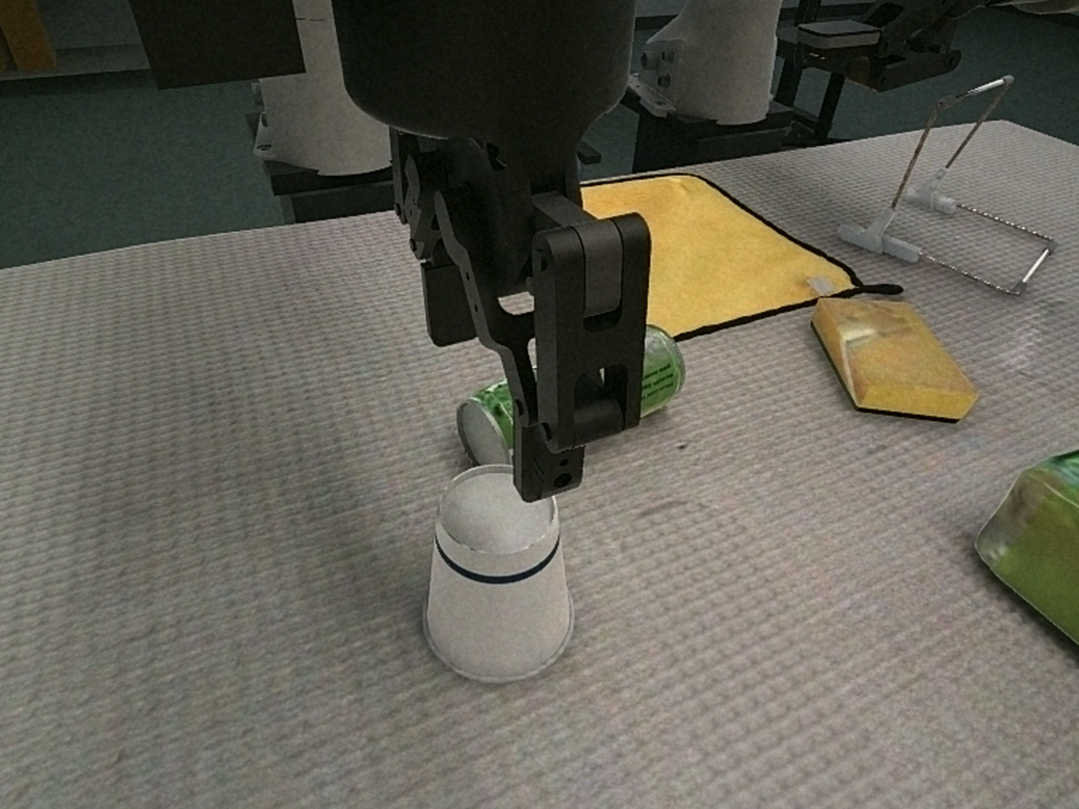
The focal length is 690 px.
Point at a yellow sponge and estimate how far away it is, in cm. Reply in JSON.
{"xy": [871, 377], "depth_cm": 45.6}
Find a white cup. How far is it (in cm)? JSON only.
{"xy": [488, 538], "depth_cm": 28.1}
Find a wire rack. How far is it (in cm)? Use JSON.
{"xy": [873, 240], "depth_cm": 64.8}
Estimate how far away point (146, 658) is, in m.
0.319
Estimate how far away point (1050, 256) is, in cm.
65.8
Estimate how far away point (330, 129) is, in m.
0.695
